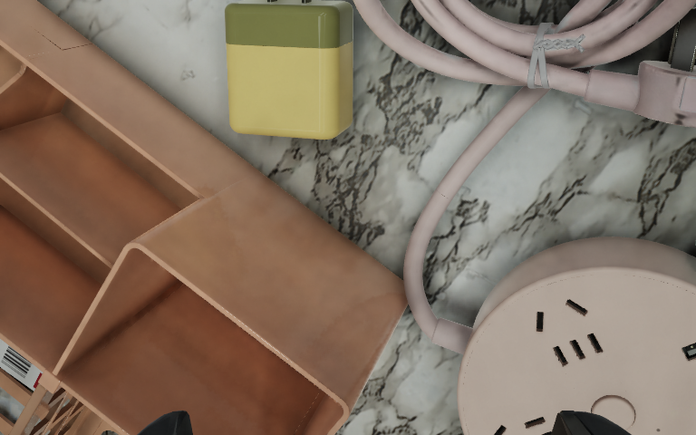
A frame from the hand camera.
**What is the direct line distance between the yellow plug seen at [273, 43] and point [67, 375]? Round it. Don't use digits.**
thirteen centimetres

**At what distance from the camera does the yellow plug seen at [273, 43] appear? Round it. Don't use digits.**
twenty-eight centimetres

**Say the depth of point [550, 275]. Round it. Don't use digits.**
twenty-eight centimetres

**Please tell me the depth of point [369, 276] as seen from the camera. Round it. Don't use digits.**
thirty-one centimetres

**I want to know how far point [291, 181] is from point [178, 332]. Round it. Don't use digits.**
seven centimetres

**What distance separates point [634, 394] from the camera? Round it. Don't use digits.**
twenty-eight centimetres

